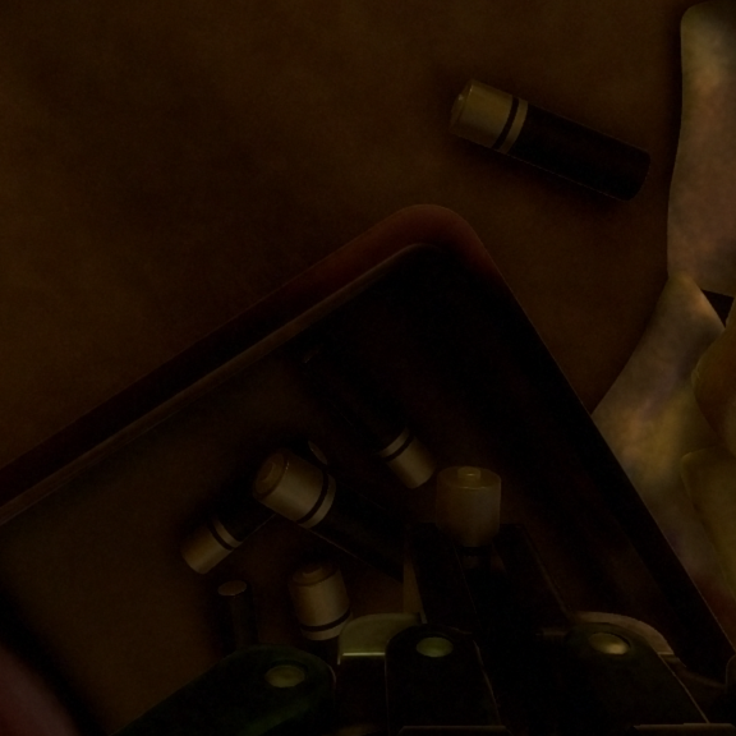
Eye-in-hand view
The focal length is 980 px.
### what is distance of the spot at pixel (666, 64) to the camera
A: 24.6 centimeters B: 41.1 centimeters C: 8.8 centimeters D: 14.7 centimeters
A: 24.6 centimeters

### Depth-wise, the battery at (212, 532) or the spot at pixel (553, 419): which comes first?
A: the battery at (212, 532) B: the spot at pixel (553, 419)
B: the spot at pixel (553, 419)

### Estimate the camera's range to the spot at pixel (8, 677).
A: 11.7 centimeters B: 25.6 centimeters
B: 25.6 centimeters

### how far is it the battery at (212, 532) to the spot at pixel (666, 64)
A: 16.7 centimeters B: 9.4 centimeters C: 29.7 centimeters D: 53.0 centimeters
A: 16.7 centimeters

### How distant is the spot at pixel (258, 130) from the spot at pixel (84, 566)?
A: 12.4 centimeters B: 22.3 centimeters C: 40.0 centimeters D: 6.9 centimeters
A: 12.4 centimeters

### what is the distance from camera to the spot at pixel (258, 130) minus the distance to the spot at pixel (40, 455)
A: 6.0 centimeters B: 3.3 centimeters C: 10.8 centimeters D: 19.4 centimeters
B: 3.3 centimeters

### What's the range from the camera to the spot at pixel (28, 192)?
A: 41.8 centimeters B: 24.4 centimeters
B: 24.4 centimeters

